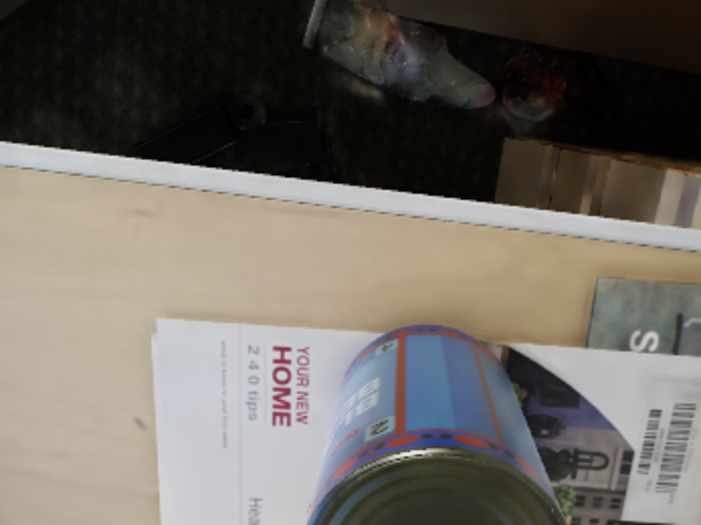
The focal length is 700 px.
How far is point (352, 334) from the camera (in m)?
0.28
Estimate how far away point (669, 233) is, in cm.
27.5
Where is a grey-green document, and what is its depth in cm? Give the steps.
Pixel: (625, 322)
Edges: (680, 355), (685, 283)
Apparent span = √((685 - 680)² + (355 - 283)²) = 72 px
Actual span ≈ 3.0 cm
Distance from the camera = focal length · actual span / apparent span = 700 · 3.0 / 72 = 29.2 cm
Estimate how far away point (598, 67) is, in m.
0.90
